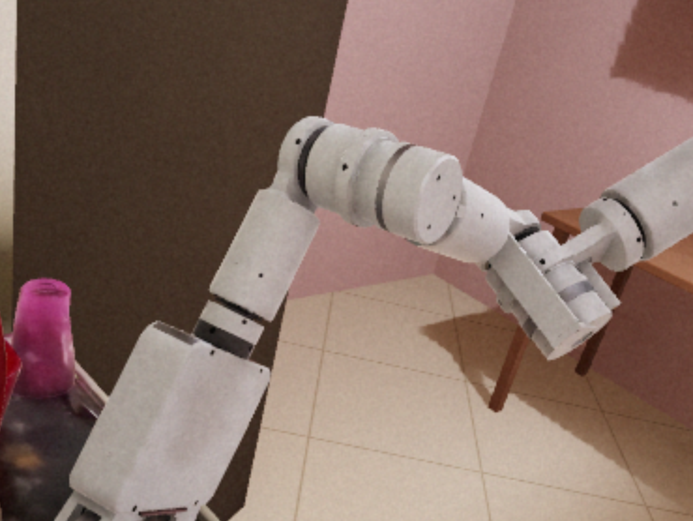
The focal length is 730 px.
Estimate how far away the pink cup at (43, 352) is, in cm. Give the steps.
True size: about 13.6 cm
Edge pixels: (43, 279), (43, 396)
Size in the image = 396 - 279 = 117 px
Depth = focal length * true size / size in the image = 730 * 13.6 / 117 = 84.9 cm
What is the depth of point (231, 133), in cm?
121.3
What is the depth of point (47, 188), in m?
0.906
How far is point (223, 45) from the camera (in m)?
1.104
